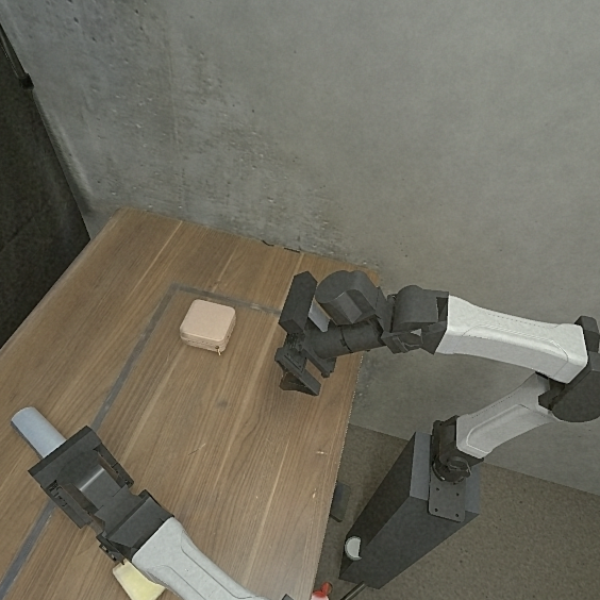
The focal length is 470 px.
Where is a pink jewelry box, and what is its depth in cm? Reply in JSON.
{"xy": [213, 326], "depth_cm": 103.2}
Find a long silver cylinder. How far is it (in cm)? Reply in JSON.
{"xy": [47, 437], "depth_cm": 82.2}
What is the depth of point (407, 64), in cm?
87.5
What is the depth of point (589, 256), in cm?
109.0
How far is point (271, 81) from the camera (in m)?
0.958
